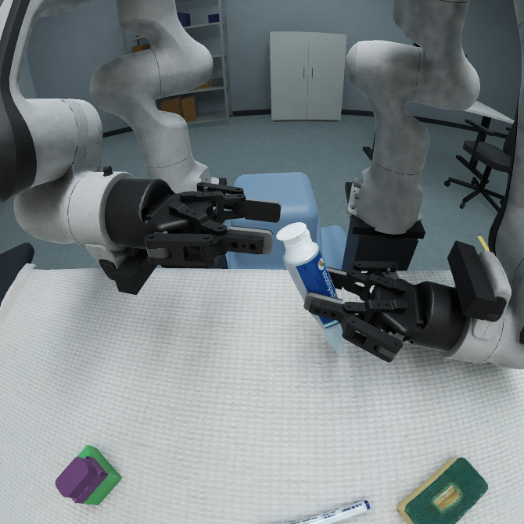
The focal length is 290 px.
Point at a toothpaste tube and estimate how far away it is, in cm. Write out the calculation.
Pixel: (297, 263)
Edges: (289, 224), (316, 292)
Apparent size = sqrt((316 - 289)^2 + (292 - 224)^2) = 73 px
Physical size ≈ 7.4 cm
Depth = focal length * physical size / apparent size = 290 * 7.4 / 73 = 29.4 cm
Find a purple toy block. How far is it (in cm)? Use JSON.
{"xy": [69, 481], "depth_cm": 19.6}
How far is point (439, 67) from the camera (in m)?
0.33
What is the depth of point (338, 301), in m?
0.29
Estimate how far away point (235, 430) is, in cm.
33.2
